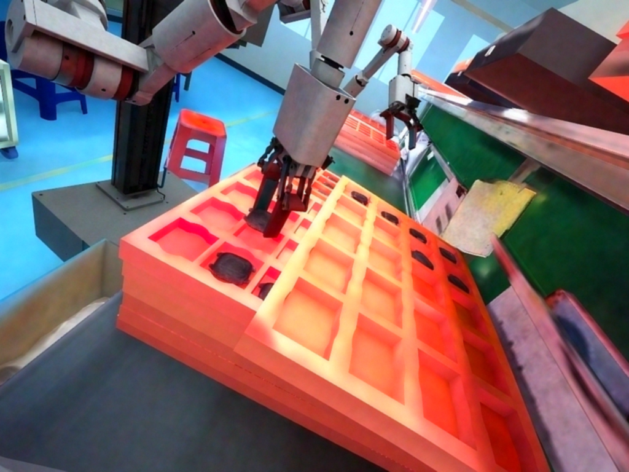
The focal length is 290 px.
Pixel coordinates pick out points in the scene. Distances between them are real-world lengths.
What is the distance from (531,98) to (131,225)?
120.2 cm

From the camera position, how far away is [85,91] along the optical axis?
1.125ft

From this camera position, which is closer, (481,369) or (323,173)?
(481,369)

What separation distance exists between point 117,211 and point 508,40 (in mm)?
1245

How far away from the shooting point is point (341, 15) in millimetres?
260

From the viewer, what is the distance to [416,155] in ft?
5.060

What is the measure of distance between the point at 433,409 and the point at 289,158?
312mm

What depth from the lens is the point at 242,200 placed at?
1.645 feet

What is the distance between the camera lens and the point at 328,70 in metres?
0.286

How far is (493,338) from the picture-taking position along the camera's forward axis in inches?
16.82

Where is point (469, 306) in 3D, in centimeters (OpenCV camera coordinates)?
(27.1, 12.3, 49.8)

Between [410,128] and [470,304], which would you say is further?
[410,128]

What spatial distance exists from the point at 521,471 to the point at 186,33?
570mm

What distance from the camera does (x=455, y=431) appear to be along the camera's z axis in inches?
11.38

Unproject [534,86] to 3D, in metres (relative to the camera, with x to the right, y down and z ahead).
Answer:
(0.259, -0.175, 0.336)

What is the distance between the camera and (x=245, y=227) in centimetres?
44.1

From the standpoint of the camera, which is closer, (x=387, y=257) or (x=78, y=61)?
(x=78, y=61)
